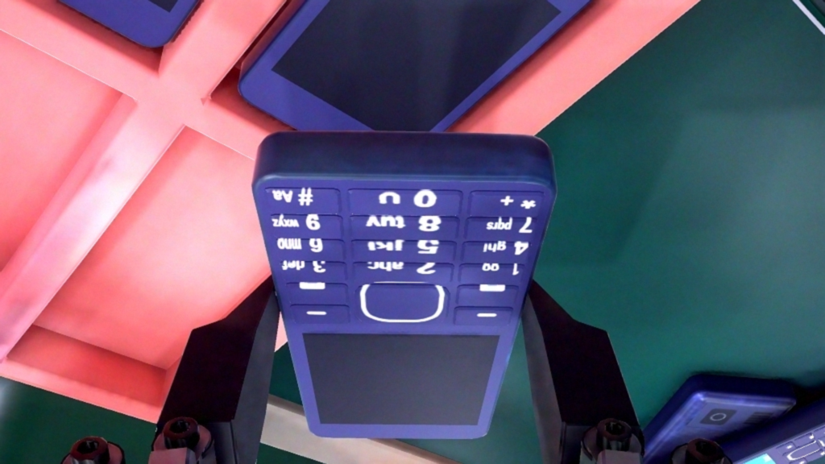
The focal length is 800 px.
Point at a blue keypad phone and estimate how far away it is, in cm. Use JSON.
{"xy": [387, 299], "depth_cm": 17.3}
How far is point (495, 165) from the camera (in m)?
0.140
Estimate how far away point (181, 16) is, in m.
0.196
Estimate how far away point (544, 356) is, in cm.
14.9
